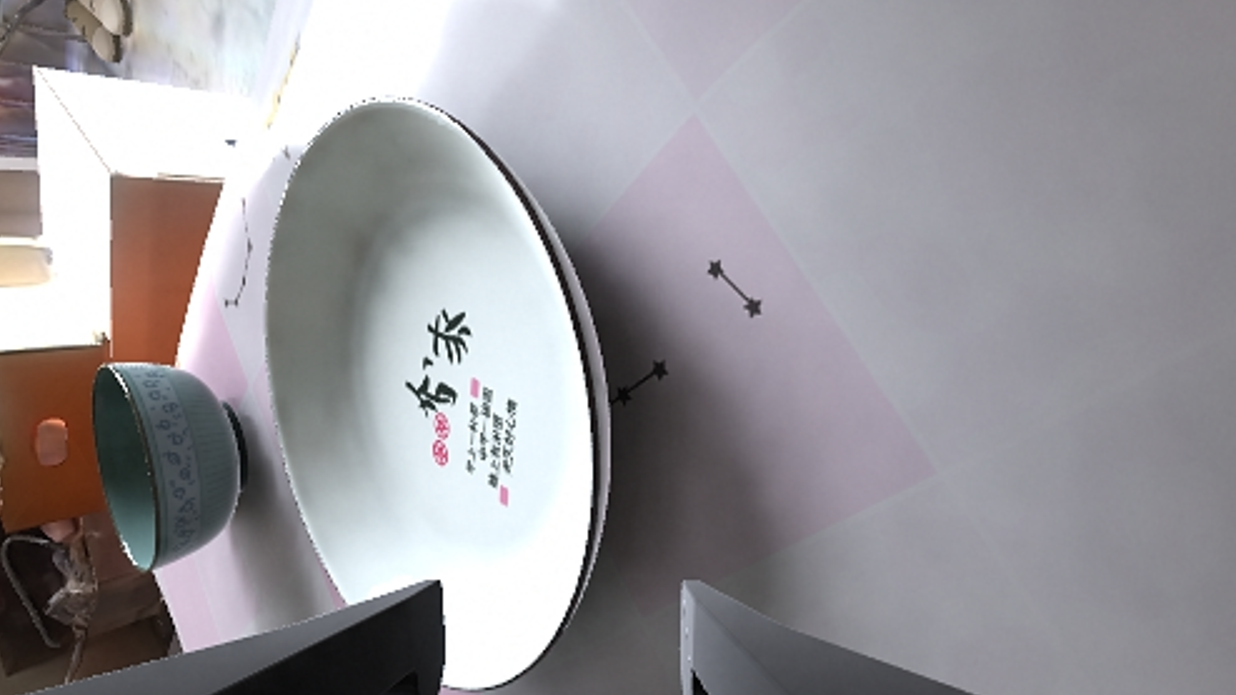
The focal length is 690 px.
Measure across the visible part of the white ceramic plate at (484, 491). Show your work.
True size ~ 17.1 cm
Edges: (379, 97), (497, 687)
Apparent size = sqrt((497 - 379)**2 + (687 - 97)**2) = 602 px
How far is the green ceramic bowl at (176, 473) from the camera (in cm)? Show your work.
True size ~ 9.8 cm
Edges: (151, 365), (193, 551)
Apparent size = sqrt((193 - 151)**2 + (551 - 365)**2) = 191 px
Distance = focal length * true size / apparent size = 690 * 9.8 / 191 = 35.4 cm
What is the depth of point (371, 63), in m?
0.245
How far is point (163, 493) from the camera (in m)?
0.326
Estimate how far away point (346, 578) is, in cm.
25.2
